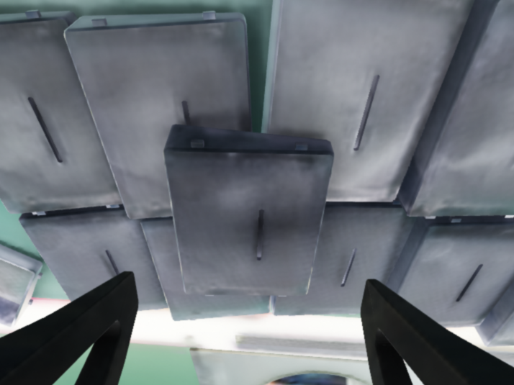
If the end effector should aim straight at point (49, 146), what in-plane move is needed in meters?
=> 0.080 to the left / 0.029 up
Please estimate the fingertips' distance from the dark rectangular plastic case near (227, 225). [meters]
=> 0.031
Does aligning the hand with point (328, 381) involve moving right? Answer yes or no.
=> Yes
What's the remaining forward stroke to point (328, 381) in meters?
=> 0.075
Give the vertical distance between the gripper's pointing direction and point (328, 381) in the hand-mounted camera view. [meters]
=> 0.147 down
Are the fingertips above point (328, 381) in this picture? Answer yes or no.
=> Yes
